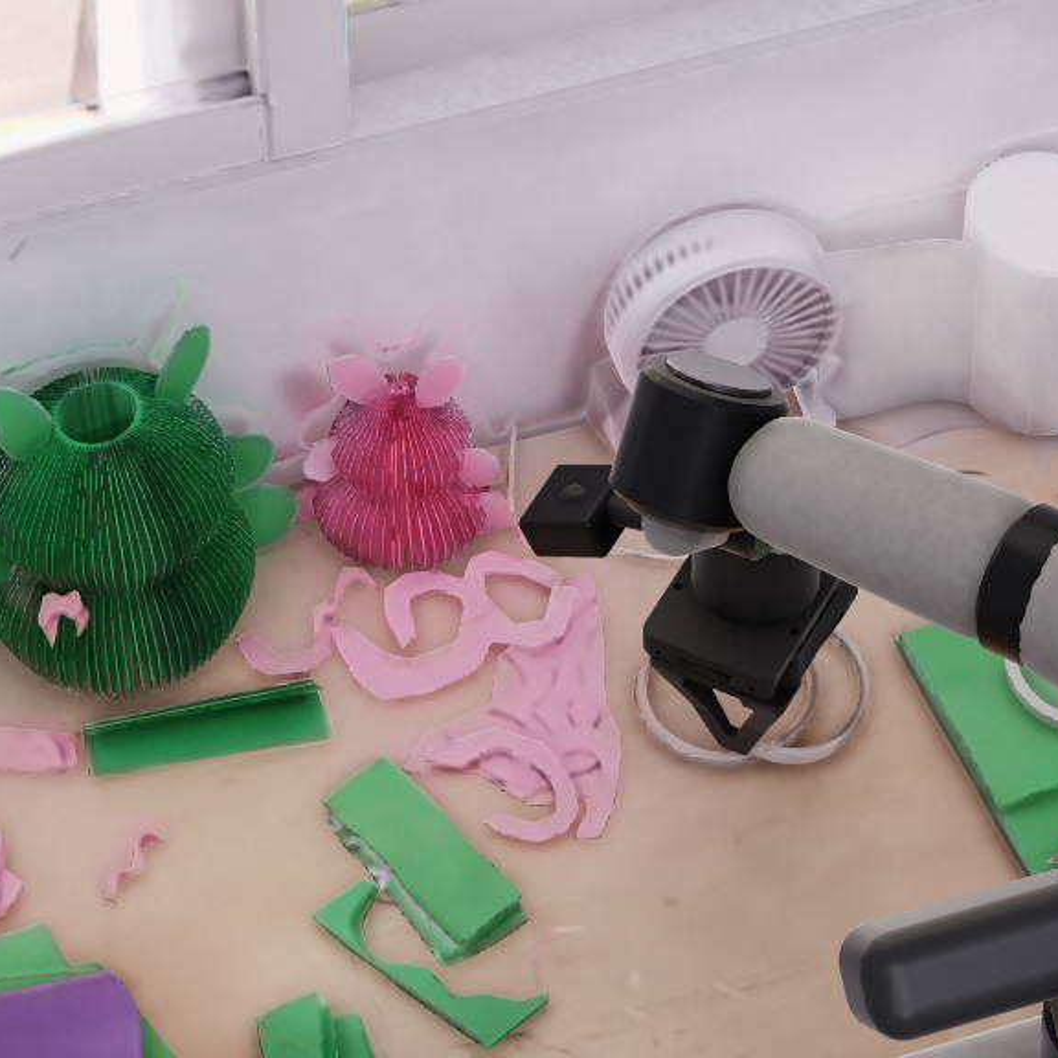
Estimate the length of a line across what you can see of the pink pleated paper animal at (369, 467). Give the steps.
True span ≈ 9.3 cm
Edges: (296, 495), (471, 430)
Apparent span = √((471 − 296)² + (495 − 430)²) = 187 px
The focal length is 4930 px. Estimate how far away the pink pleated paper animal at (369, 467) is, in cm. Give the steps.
Depth = focal length × true span / apparent span = 4930 × 9.3 / 187 = 245.2 cm
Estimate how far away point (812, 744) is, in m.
2.295
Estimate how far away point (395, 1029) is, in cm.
218.9
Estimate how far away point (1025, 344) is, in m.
2.367
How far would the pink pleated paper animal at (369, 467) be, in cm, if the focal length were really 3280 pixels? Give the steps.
Depth = focal length × true span / apparent span = 3280 × 9.3 / 187 = 163.1 cm
